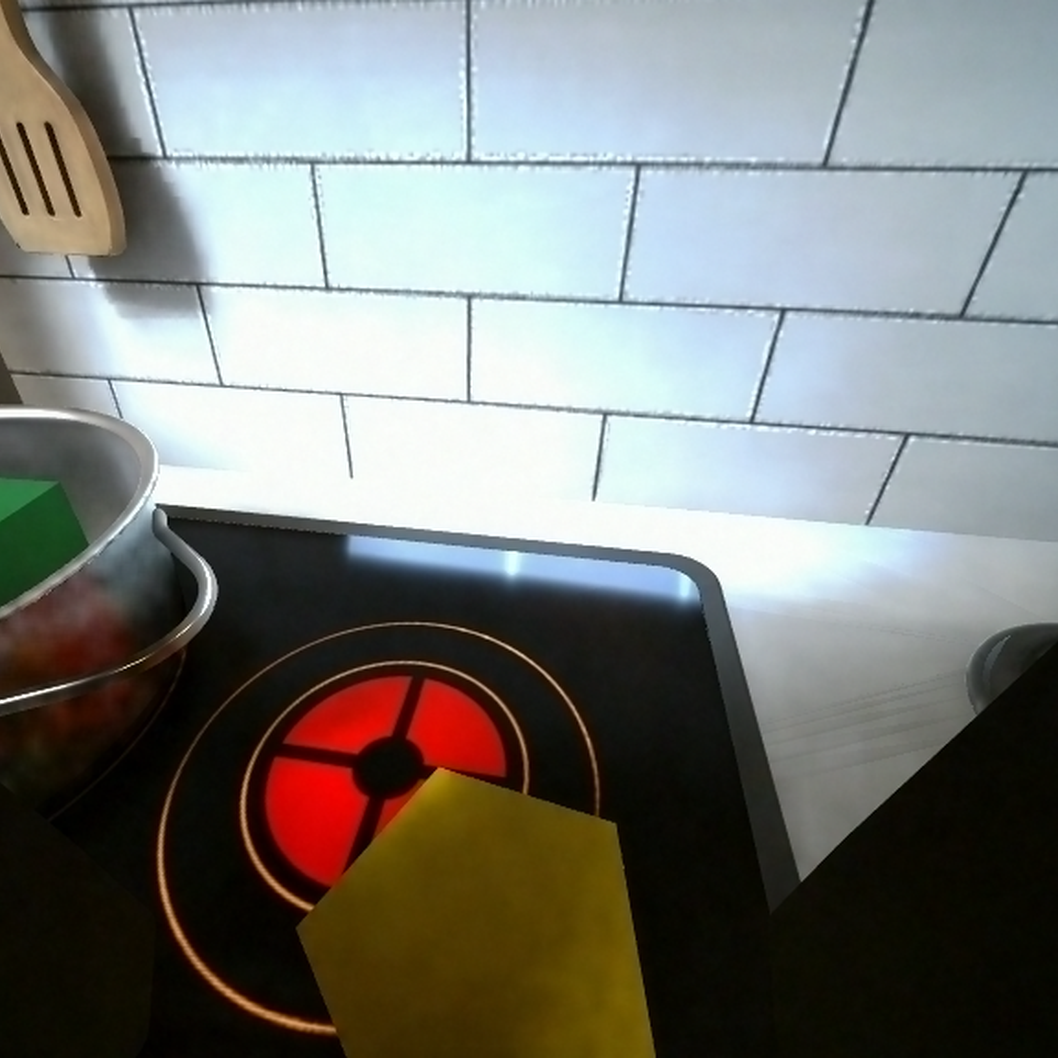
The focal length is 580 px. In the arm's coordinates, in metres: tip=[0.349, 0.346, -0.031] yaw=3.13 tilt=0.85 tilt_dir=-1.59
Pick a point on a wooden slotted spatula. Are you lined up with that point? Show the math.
Wooden slotted spatula: at (37, 175)
Spot straight below the gripper: (463, 988)
Gap right in the picture ≈ -0.131 m
Gap up in the picture ≈ 0.181 m
Picture right, in the arm's axes = (cos(yaw), sin(yaw)) = (cos(3.13), sin(3.13)) = (-1.000, 0.012)
Picture up, in the arm's axes = (-sin(yaw), cos(yaw)) = (-0.012, -1.000)
Move = gap right * picture right + gap up * picture up = -0.131 * (-1.000, 0.012) + 0.181 * (-0.012, -1.000) = (0.129, -0.183) m
New position = tip + move = (0.349, 0.346) + (0.129, -0.183) = (0.478, 0.163) m
Distance to move = sqrt(0.129^2 + (-0.183)^2) = 0.224 m
Lined up (within 0.02 m)? 0.224 >= 0.02, so no
